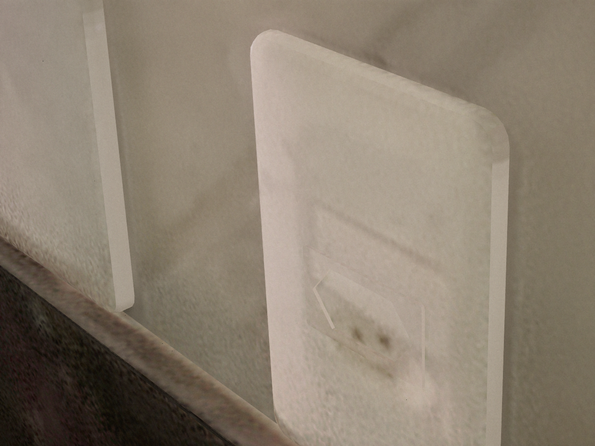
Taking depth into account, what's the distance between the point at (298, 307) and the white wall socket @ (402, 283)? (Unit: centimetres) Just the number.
4.6

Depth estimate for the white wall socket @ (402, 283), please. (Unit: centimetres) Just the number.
33.0

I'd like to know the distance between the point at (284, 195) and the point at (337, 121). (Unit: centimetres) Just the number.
3.4

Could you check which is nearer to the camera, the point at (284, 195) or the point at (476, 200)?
point at (476, 200)

